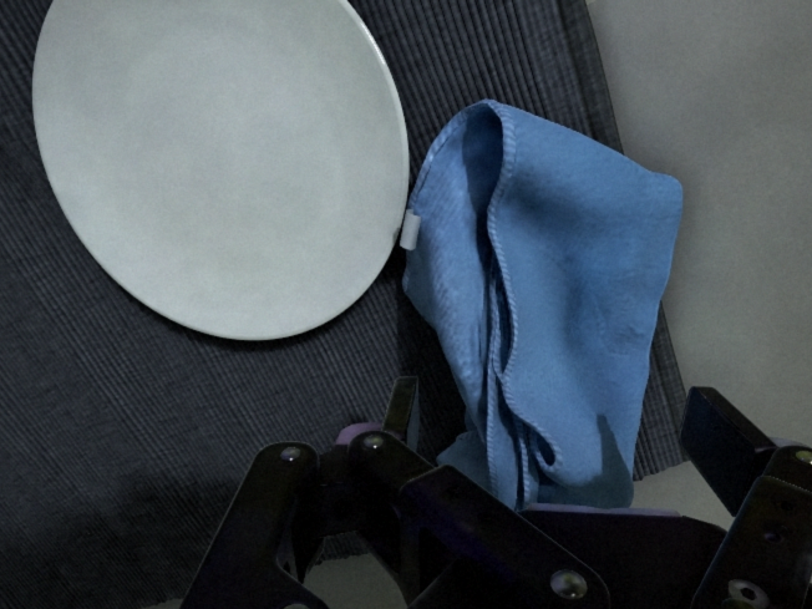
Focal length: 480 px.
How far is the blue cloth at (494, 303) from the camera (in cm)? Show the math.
Physical size ≈ 10.1 cm
Edge pixels: (403, 288), (655, 331)
Size in pixels = √((655 − 403)² + (331 − 288)²) = 256 px
Distance from the camera = focal length × physical size / size in pixels = 480 × 10.1 / 256 = 18.9 cm
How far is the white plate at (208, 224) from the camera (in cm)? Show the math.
Physical size ≈ 13.9 cm
Edge pixels: (45, 169), (409, 169)
Size in pixels = 409 − 45 = 364 px
Distance from the camera = focal length × physical size / size in pixels = 480 × 13.9 / 364 = 18.3 cm
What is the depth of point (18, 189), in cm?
20.1
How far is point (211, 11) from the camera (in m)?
0.163
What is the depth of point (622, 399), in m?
0.202
